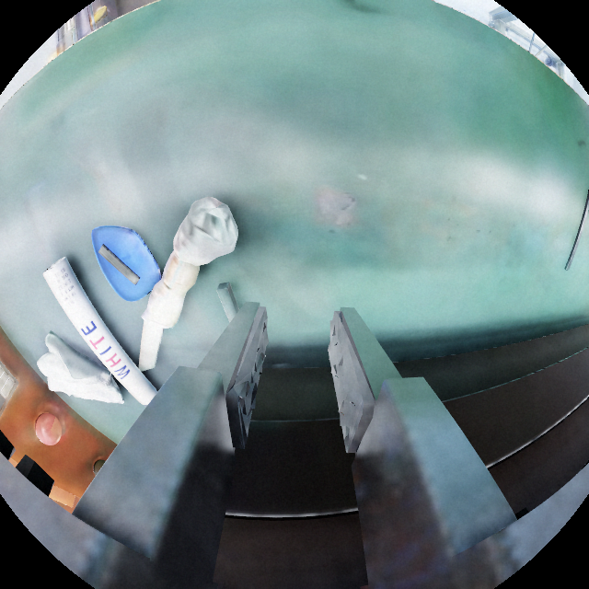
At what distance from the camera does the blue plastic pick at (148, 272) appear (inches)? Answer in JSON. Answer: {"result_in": 3.7}
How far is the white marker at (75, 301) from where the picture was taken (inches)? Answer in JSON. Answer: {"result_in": 3.5}
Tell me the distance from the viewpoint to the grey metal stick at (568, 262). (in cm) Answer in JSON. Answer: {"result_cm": 10.0}
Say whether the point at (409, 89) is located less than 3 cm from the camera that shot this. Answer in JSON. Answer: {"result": false}
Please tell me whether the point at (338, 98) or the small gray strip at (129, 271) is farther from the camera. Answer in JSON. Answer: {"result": "small gray strip at (129, 271)"}
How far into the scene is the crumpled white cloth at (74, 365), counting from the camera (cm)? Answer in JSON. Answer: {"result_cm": 11.8}
